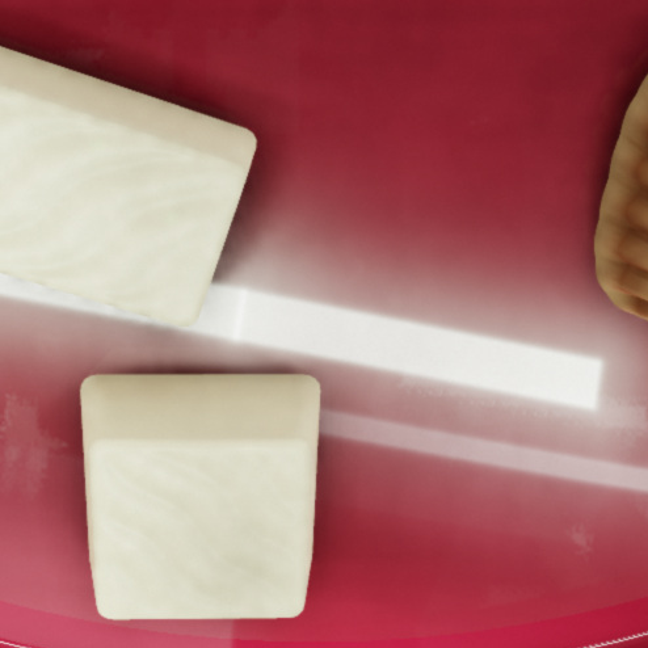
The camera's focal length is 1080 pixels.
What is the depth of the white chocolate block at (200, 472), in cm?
12.4
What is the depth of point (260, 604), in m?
0.12
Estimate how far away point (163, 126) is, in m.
0.10
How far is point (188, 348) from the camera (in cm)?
12.4
